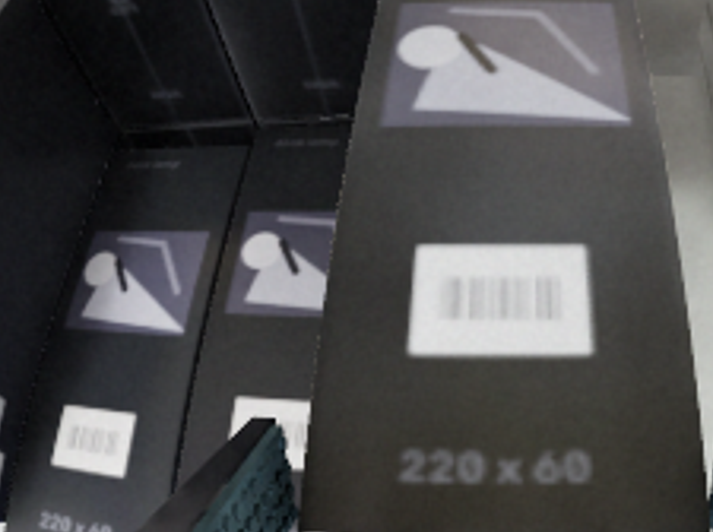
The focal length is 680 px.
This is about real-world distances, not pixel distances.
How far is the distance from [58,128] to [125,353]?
10.0 centimetres

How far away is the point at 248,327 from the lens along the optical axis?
0.257m

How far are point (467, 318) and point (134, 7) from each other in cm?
20.6

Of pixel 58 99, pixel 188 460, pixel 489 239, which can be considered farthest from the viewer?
pixel 58 99

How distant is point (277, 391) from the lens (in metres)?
0.242

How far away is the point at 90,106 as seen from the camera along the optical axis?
0.979 ft

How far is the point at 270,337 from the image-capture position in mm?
253

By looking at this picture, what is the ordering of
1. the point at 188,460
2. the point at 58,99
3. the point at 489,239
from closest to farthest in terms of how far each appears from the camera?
the point at 489,239
the point at 188,460
the point at 58,99

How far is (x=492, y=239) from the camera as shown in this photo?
0.454ft

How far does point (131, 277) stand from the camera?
0.280 m

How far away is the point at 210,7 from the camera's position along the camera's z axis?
10.18 inches

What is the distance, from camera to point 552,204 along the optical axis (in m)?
0.140

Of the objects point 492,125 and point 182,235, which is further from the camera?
point 182,235

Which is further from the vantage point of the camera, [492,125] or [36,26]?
[36,26]

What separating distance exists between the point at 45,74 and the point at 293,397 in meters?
0.168

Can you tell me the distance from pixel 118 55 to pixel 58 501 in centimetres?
18.4

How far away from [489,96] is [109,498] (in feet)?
0.628

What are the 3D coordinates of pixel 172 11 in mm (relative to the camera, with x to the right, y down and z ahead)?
(-78, -100, 258)

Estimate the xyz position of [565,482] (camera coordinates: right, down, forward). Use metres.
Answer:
(0.035, 0.038, 0.111)

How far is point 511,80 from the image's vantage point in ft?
0.525

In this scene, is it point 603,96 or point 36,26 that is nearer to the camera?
point 603,96

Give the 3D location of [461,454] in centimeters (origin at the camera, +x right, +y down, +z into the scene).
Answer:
(1.8, 3.4, 11.7)
